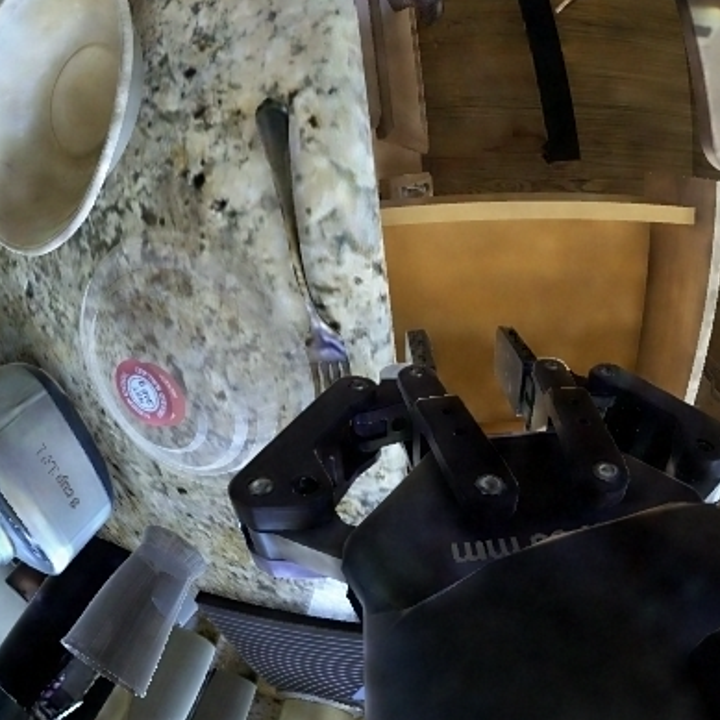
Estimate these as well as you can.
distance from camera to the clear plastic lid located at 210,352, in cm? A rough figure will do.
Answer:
24 centimetres
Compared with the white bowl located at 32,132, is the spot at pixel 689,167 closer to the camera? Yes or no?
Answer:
No
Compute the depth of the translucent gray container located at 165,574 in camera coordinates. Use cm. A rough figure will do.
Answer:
37 centimetres
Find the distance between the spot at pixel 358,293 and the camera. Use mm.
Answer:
237 millimetres
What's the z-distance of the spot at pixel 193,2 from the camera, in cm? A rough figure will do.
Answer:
17 centimetres
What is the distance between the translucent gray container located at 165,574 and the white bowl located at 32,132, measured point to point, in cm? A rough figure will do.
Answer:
44 centimetres
